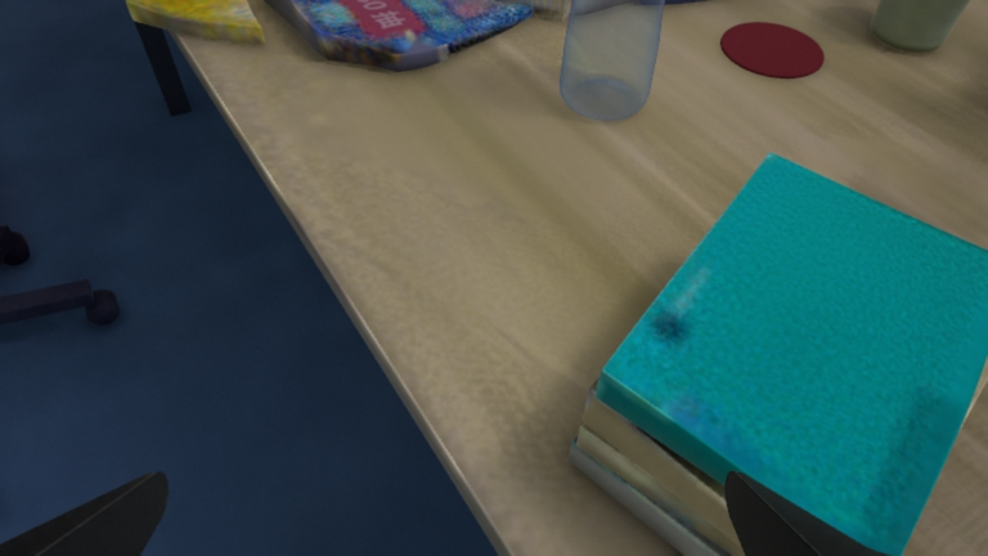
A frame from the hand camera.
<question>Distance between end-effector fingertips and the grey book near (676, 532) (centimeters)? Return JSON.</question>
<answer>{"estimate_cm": 24.9}</answer>
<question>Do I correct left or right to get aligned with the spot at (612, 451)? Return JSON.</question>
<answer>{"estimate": "right"}</answer>
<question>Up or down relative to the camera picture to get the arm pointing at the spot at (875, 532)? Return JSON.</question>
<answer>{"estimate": "down"}</answer>
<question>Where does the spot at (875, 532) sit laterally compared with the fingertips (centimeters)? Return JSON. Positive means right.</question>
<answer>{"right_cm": 14.9}</answer>
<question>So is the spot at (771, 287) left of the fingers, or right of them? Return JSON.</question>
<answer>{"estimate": "right"}</answer>
